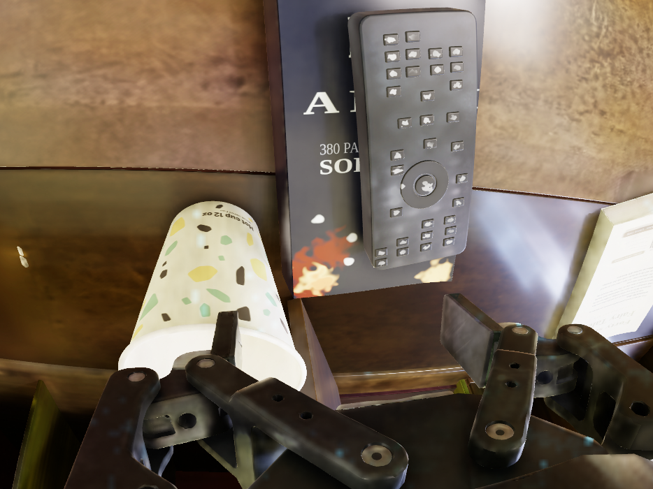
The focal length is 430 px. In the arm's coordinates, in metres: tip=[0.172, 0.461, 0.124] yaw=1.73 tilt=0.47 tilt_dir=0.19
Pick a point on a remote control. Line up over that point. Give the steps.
Remote control: pixel (428, 193)
Where the gripper would land: (309, 198)
Gap right in the image ≈ 0.058 m
Gap up in the image ≈ 0.015 m
Image right, in the arm's axes = (cos(yaw), sin(yaw)) = (cos(1.73), sin(1.73)) = (-0.159, 0.987)
Image up, in the arm's axes = (-sin(yaw), cos(yaw)) = (-0.987, -0.159)
Move = gap right * image right + gap up * image up = 0.058 * (-0.159, 0.987) + 0.015 * (-0.987, -0.159) = (-0.024, 0.055) m
Target = tip + move = (0.172, 0.461) + (-0.024, 0.055) = (0.148, 0.516) m
Distance to move = sqrt((-0.024)^2 + 0.055^2) = 0.060 m
Lined up before the move (within 0.02 m)? 0.060 >= 0.02, so no
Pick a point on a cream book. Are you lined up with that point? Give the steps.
Cream book: pixel (616, 290)
Where the gripper would land: (309, 198)
Gap right in the image ≈ 0.330 m
Gap up in the image ≈ -0.133 m
Image right, in the arm's axes = (cos(yaw), sin(yaw)) = (cos(1.73), sin(1.73)) = (-0.159, 0.987)
Image up, in the arm's axes = (-sin(yaw), cos(yaw)) = (-0.987, -0.159)
Move = gap right * image right + gap up * image up = 0.330 * (-0.159, 0.987) + (-0.133) * (-0.987, -0.159) = (0.079, 0.347) m
Target = tip + move = (0.172, 0.461) + (0.079, 0.347) = (0.251, 0.808) m
Distance to move = sqrt(0.079^2 + 0.347^2) = 0.356 m
Lined up (within 0.02 m)? 0.356 >= 0.02, so no
